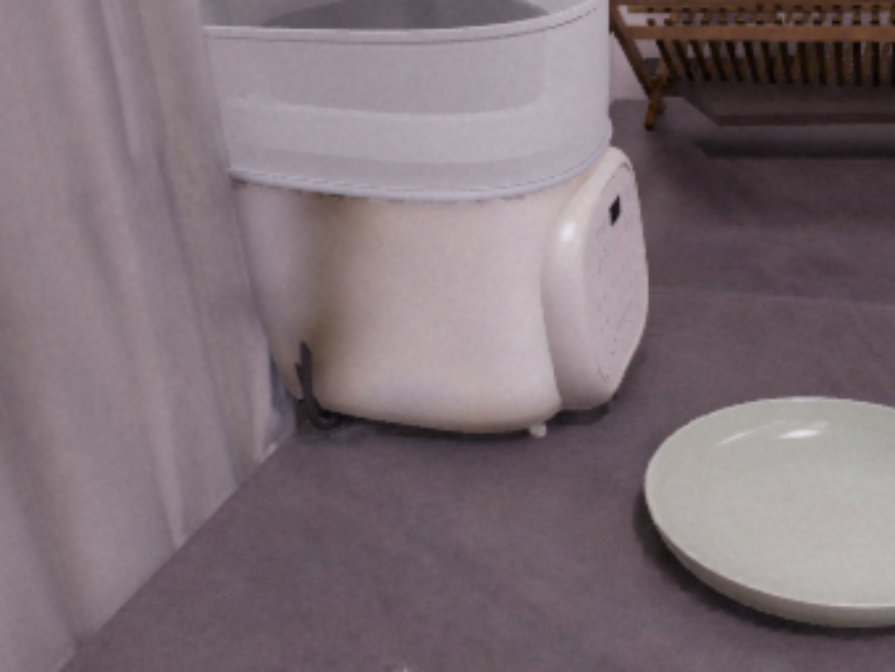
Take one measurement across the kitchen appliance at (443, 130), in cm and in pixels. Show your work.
Real size: about 23.1 cm
Opposite edges: (228, 156), (608, 111)
Apparent size = sqrt((608 - 228)^2 + (156 - 111)^2) = 383 px
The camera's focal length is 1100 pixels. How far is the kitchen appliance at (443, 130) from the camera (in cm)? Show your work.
Depth = focal length * real size / apparent size = 1100 * 23.1 / 383 = 66.3 cm
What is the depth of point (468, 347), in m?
0.659
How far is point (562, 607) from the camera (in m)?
0.565
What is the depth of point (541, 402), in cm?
69.2
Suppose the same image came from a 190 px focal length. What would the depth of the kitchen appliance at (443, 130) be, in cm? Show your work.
Depth = focal length * real size / apparent size = 190 * 23.1 / 383 = 11.5 cm
